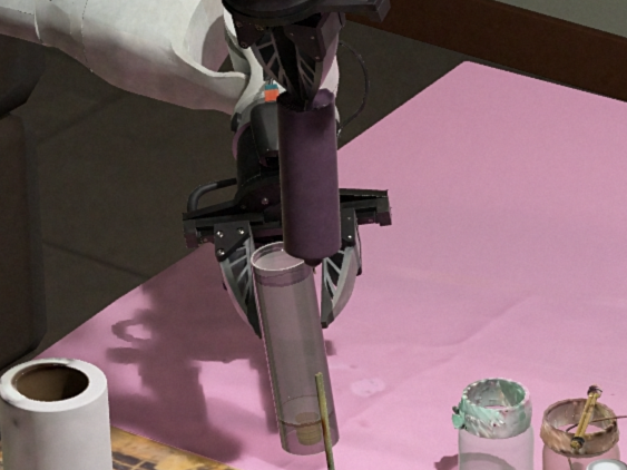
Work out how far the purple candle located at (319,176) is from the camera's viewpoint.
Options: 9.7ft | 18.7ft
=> 9.7ft
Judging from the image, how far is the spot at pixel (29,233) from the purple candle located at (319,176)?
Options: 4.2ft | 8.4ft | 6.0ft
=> 6.0ft
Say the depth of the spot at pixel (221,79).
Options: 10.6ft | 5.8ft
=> 10.6ft
